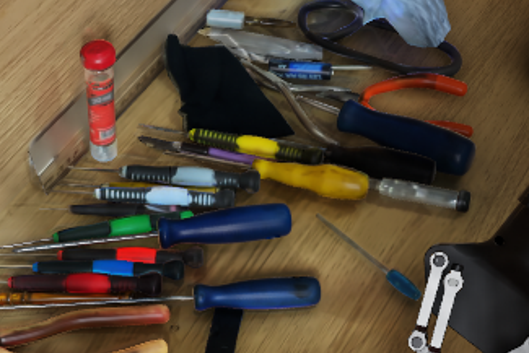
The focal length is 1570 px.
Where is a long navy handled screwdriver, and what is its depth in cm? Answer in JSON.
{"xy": [275, 287], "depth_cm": 99.2}
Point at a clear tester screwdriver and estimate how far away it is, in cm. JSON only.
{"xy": [445, 200], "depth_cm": 106.3}
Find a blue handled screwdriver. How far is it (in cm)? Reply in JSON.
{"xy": [225, 223], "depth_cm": 103.4}
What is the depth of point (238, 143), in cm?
110.6
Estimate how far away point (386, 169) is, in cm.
107.9
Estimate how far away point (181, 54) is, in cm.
117.9
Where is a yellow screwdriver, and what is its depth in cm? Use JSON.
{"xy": [321, 174], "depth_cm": 106.9}
